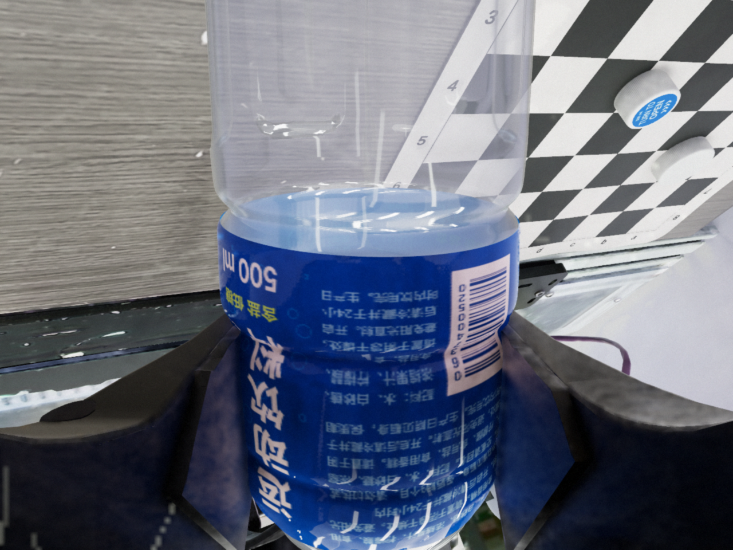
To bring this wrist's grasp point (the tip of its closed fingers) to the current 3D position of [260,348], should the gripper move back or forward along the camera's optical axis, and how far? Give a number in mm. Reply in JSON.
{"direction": "back", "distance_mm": 34}

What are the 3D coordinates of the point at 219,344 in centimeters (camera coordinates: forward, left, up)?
(10.9, 2.7, -1.3)

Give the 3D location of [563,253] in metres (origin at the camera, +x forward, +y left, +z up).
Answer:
(0.523, -0.176, 0.019)

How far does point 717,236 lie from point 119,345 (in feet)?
1.951

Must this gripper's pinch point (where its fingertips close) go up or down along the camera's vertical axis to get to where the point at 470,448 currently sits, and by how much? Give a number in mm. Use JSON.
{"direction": "down", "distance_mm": 31}

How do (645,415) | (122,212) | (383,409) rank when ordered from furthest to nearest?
(122,212), (383,409), (645,415)

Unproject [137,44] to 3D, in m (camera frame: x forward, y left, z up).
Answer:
(0.202, 0.079, 0.079)

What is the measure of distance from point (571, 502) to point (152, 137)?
0.214 meters

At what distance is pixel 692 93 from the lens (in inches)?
13.61

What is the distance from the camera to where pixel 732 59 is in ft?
1.077

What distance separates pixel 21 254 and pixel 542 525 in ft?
0.881

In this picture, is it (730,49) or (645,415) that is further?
(730,49)

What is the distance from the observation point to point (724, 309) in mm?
629

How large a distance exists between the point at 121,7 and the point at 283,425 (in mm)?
152

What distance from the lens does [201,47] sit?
0.211 meters

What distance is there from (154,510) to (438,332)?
0.052m

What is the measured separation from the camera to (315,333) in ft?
0.333

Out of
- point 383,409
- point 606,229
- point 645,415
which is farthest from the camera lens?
point 606,229

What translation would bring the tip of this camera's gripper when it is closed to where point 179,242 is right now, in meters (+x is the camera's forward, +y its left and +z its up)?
(0.168, 0.100, 0.021)

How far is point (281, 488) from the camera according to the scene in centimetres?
11.7

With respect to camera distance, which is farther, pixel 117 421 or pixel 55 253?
pixel 55 253

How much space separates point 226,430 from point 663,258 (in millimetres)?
647

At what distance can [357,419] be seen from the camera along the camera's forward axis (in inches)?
4.15

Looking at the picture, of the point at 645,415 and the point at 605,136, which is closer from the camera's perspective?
the point at 645,415

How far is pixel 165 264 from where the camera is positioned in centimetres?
32.7

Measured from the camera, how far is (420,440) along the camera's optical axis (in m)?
0.109

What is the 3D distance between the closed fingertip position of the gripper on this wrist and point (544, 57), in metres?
0.186
